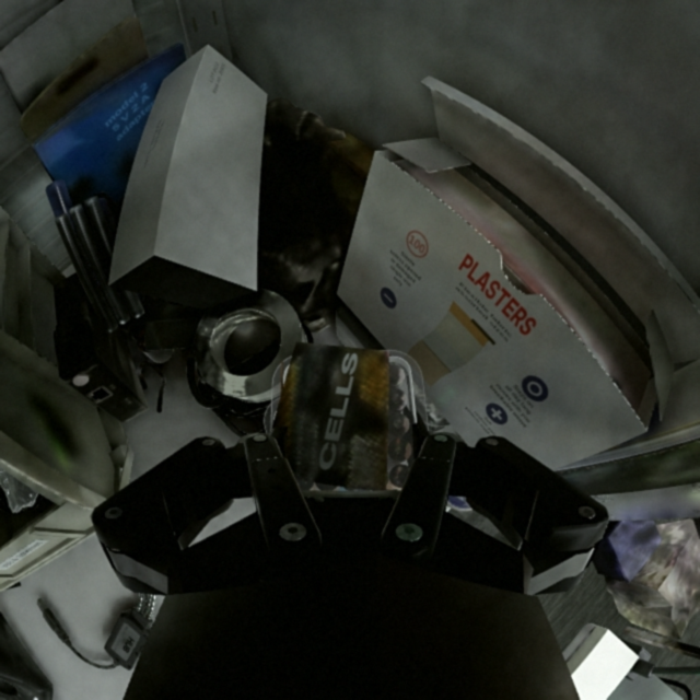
Operator: How far into the scene is the dark cylinders at pixel column 74, row 221, counting from the camera, in metres? Format: JSON
Robot: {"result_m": 0.138}
Operator: Distance of the point at column 648, row 229 from the lens, in metres? Format: JSON
Robot: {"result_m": 0.086}
Operator: For the point at column 242, row 360 and the point at column 117, row 571, which is farther from the camera? Format: JSON
Robot: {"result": "point at column 242, row 360"}
Operator: Work out how far the point at column 473, row 7 is from the camera's viewpoint. [metres] Format: JSON
Robot: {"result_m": 0.078}
Operator: what is distance of the point at column 364, row 119 to the camera
[metres] Format: JSON
Robot: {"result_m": 0.178}
Operator: Can you tell me whether the point at column 76, row 420 or the point at column 141, row 229 is closer to the camera? Format: JSON
Robot: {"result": "point at column 141, row 229"}
